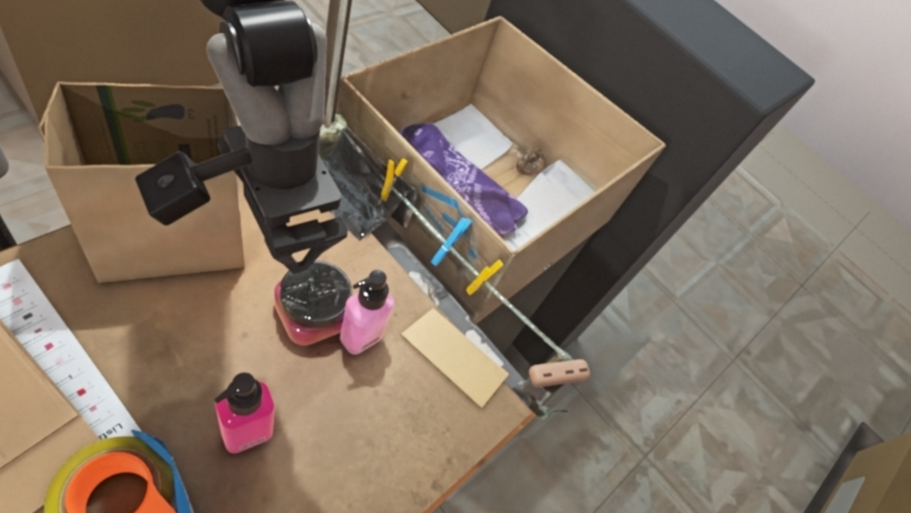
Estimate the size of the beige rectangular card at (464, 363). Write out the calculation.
Actual size ≈ 14.8 cm
Opposite edges: (415, 321), (495, 391)
Size in the image = √((495 − 415)² + (391 − 321)²) = 106 px
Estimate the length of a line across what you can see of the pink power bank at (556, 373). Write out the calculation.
Actual size ≈ 8.6 cm
Opposite edges: (529, 377), (588, 369)
Size in the image = √((588 − 529)² + (377 − 369)²) = 60 px
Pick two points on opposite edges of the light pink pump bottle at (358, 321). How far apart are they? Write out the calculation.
Actual size ≈ 5.9 cm
Opposite edges: (343, 319), (386, 326)
Size in the image = √((386 − 343)² + (326 − 319)²) = 44 px
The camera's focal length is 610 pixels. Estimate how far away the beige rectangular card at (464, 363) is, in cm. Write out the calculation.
Depth = focal length × actual size / size in the image = 610 × 14.8 / 106 = 85.2 cm
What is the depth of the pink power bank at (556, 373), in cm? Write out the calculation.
Depth = focal length × actual size / size in the image = 610 × 8.6 / 60 = 87.4 cm
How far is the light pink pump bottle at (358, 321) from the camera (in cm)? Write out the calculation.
Depth = focal length × actual size / size in the image = 610 × 5.9 / 44 = 81.8 cm
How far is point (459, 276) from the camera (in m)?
1.027
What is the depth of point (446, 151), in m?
1.229
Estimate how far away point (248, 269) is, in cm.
84.5
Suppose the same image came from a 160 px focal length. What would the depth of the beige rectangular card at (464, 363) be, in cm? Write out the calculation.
Depth = focal length × actual size / size in the image = 160 × 14.8 / 106 = 22.3 cm
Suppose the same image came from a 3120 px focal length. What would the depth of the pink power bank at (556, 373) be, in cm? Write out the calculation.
Depth = focal length × actual size / size in the image = 3120 × 8.6 / 60 = 447.2 cm
